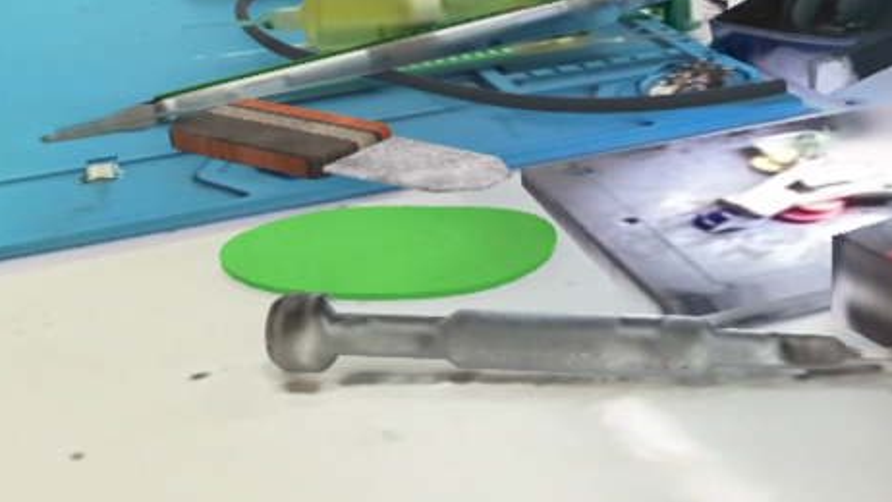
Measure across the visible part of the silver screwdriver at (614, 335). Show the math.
Physical span ≈ 10.4 cm
Edge pixels: (264, 331), (841, 339)
Span in the image = √((841 - 264)² + (339 - 331)²) = 577 px
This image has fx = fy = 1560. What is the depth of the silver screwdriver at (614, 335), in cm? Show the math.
Distance from the camera = focal length × physical span / span in the image = 1560 × 10.4 / 577 = 28.1 cm
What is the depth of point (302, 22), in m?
0.473
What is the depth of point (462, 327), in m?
0.281
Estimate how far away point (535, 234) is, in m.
0.340
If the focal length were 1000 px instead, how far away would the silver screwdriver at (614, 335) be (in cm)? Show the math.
Distance from the camera = focal length × physical span / span in the image = 1000 × 10.4 / 577 = 18.0 cm
